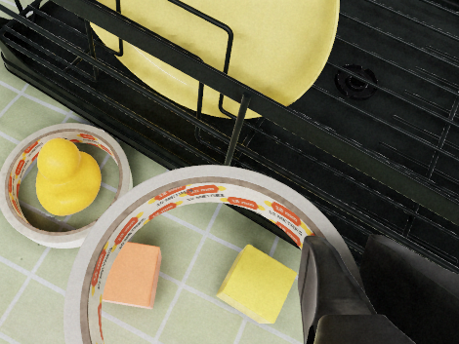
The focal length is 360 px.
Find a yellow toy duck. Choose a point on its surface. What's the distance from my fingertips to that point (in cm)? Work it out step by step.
Where the fingertips would meet: pixel (331, 254), depth ~ 11.9 cm
Yellow toy duck: pixel (57, 189), depth ~ 24.3 cm
Forward = object depth - fingertip depth = 24.3 - 11.9 = 12.4 cm
Right of the fingertips ~ -13.7 cm
Down from the fingertips ~ -1.7 cm
Straight-line distance = sqrt(forward**2 + right**2 + down**2) = sqrt(12.4**2 + (-13.7)**2 + (-1.7)**2) = 18.6 cm
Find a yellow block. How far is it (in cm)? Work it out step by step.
Position in the image: (261, 296)
Edges: (229, 268), (284, 301)
Apparent span = sqrt((284 - 229)**2 + (301 - 268)**2) = 64 px
True span ~ 4.0 cm
Depth = focal length * true span / apparent span = 360 * 4.0 / 64 = 22.5 cm
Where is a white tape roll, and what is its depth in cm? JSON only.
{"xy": [152, 197], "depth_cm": 12.4}
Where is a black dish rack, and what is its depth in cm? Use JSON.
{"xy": [350, 148], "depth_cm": 14.5}
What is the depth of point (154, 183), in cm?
12.6
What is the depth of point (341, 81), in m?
0.301
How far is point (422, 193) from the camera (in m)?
0.142
